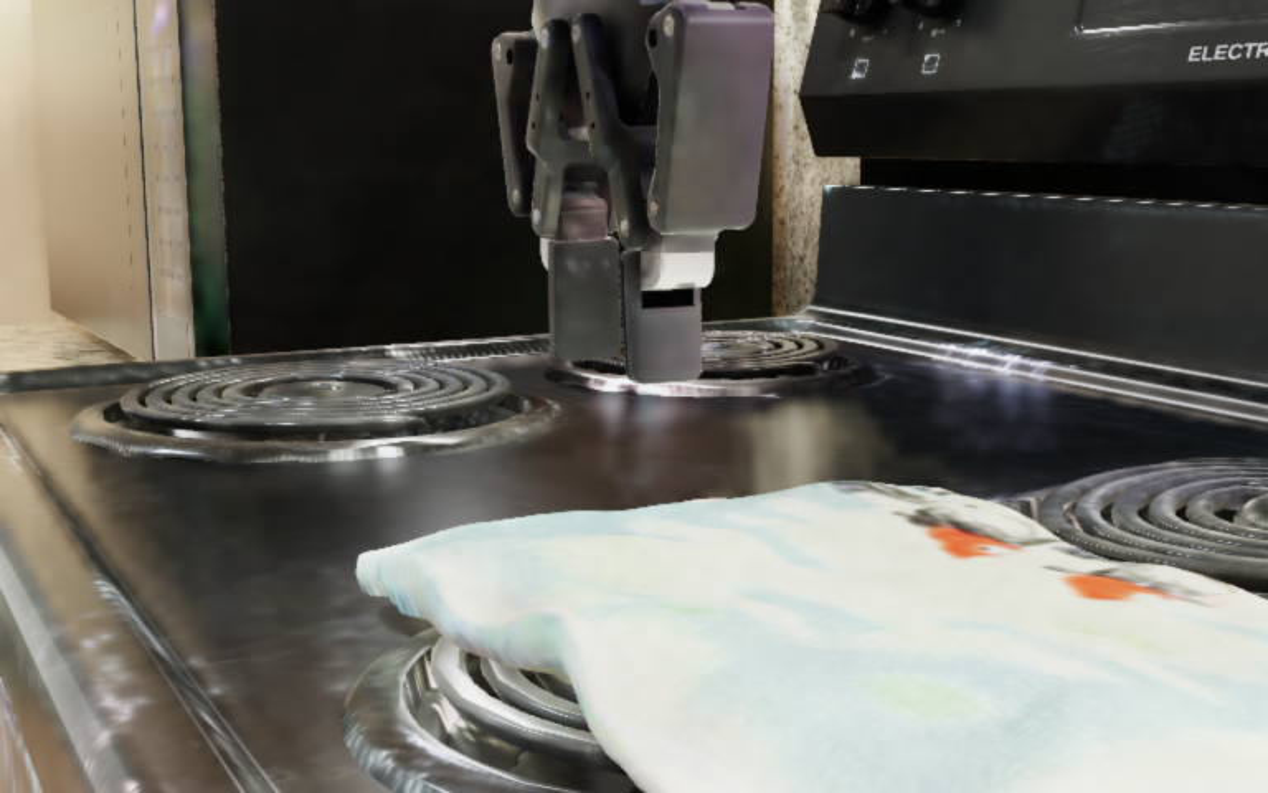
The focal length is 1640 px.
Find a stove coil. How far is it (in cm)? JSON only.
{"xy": [238, 402], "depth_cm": 75.4}
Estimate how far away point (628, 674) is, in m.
0.34
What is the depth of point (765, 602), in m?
0.39
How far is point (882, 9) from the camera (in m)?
1.01
